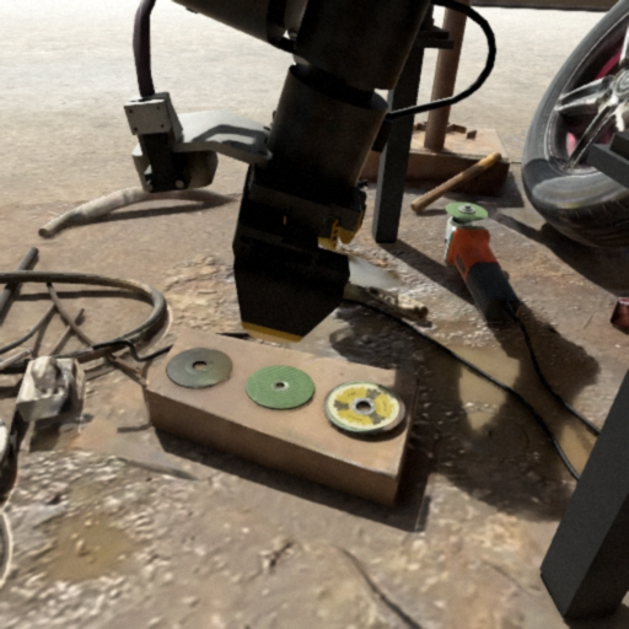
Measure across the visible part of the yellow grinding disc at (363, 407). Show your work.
Actual span ≈ 8.6 cm
Opposite edges: (321, 407), (405, 407)
Apparent span = 405 − 321 = 84 px
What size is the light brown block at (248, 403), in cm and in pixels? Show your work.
Actual span ≈ 28.0 cm
Opposite edges: (151, 380), (407, 441)
Apparent span = √((407 − 151)² + (441 − 380)²) = 263 px
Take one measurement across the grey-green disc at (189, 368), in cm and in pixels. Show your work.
Actual span ≈ 7.3 cm
Opposite edges: (166, 368), (232, 368)
Apparent span = 232 − 166 = 66 px
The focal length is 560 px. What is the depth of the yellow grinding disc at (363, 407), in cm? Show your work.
Depth = focal length × actual span ÷ apparent span = 560 × 8.6 ÷ 84 = 57.3 cm
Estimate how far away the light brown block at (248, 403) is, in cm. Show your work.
Depth = focal length × actual span ÷ apparent span = 560 × 28.0 ÷ 263 = 59.6 cm
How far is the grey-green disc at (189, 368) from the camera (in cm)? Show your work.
Depth = focal length × actual span ÷ apparent span = 560 × 7.3 ÷ 66 = 61.9 cm
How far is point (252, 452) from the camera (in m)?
0.581
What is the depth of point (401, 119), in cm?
96.3
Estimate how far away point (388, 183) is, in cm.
102.2
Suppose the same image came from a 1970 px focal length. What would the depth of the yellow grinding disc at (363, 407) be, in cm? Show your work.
Depth = focal length × actual span ÷ apparent span = 1970 × 8.6 ÷ 84 = 201.7 cm
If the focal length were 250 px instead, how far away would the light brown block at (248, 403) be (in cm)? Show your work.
Depth = focal length × actual span ÷ apparent span = 250 × 28.0 ÷ 263 = 26.6 cm
